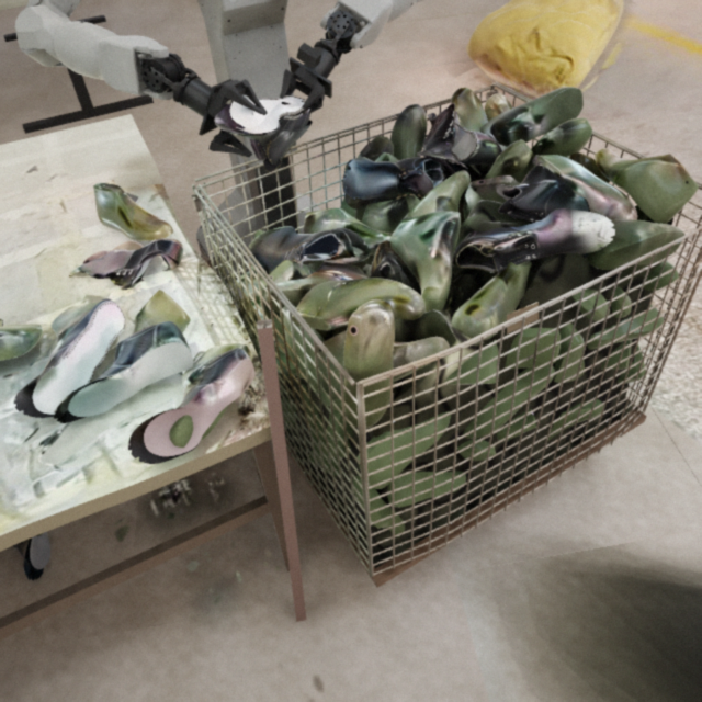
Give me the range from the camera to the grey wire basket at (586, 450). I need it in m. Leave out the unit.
1.82
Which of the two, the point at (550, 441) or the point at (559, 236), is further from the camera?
point at (550, 441)
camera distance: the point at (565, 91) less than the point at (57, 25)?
No.
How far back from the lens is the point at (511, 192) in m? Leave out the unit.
1.54
